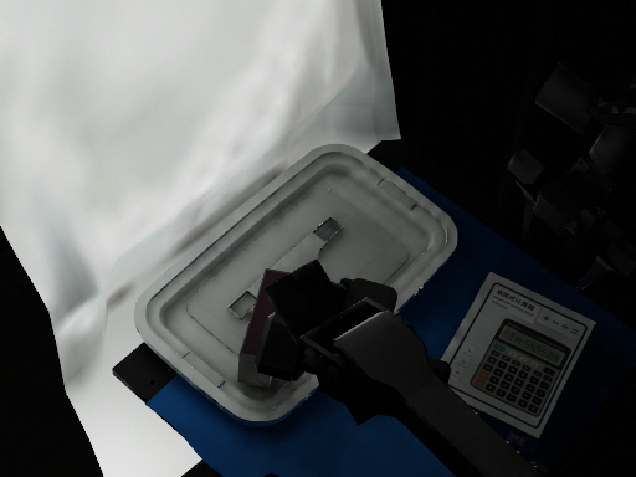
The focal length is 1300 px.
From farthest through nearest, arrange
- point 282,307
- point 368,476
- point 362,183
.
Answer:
point 362,183 > point 368,476 > point 282,307

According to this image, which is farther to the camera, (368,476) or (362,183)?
(362,183)

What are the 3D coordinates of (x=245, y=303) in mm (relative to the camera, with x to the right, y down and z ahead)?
(-86, 77, 1536)

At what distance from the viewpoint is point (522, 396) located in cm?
145.3

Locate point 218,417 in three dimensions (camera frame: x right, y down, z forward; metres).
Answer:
(-0.112, 0.200, 1.452)

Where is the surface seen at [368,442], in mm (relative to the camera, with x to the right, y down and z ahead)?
(56, 228, 1449)

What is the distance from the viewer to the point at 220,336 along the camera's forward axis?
1.508 metres

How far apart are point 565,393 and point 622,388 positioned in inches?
2.76

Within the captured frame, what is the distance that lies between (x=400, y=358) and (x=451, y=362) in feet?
1.323

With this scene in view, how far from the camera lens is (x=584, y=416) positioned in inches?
58.60

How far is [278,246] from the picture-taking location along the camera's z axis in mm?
1586

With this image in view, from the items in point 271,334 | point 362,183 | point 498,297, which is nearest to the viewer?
point 271,334

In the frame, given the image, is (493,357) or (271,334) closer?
(271,334)

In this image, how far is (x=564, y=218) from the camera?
4.277 ft

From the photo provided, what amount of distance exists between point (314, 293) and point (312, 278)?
0.044 ft

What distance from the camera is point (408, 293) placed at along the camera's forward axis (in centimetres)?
154.3

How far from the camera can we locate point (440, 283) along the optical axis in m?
1.578

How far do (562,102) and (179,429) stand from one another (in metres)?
0.546

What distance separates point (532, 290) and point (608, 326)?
0.100 metres

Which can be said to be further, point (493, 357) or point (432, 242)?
point (432, 242)

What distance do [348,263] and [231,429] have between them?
26.1 cm

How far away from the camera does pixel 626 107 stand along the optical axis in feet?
4.102

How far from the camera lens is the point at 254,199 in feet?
5.268
